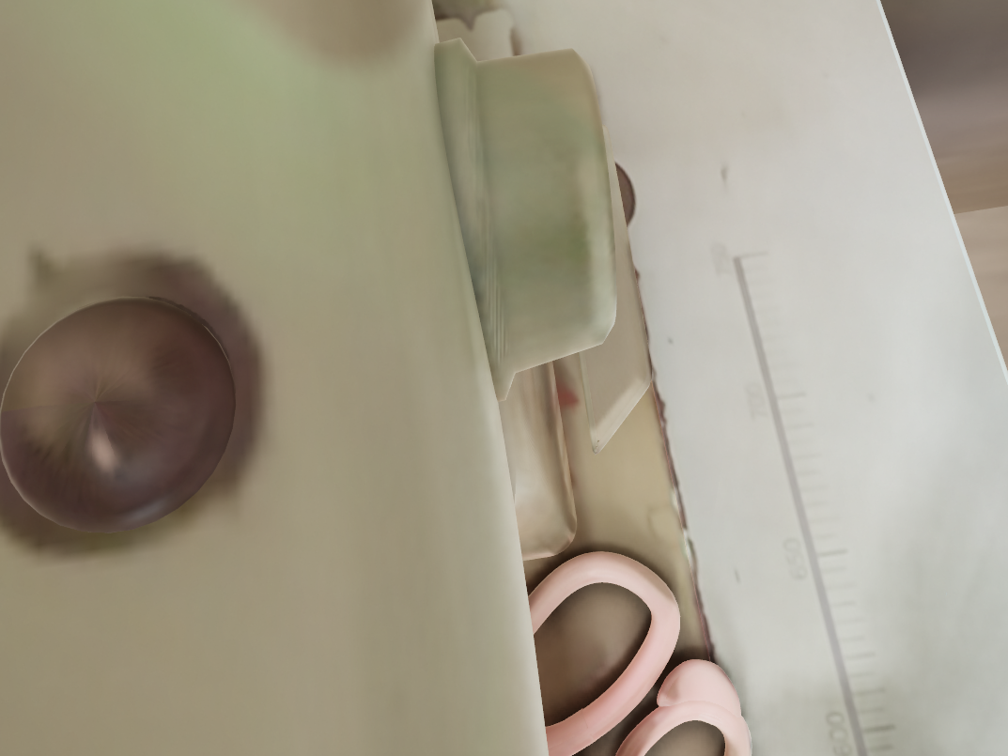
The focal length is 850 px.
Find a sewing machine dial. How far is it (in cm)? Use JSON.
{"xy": [518, 119], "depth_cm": 12.6}
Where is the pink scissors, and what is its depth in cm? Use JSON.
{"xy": [638, 684], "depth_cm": 24.7}
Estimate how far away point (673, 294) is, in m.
0.298
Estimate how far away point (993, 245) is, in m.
1.102
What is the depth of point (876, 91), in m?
0.315
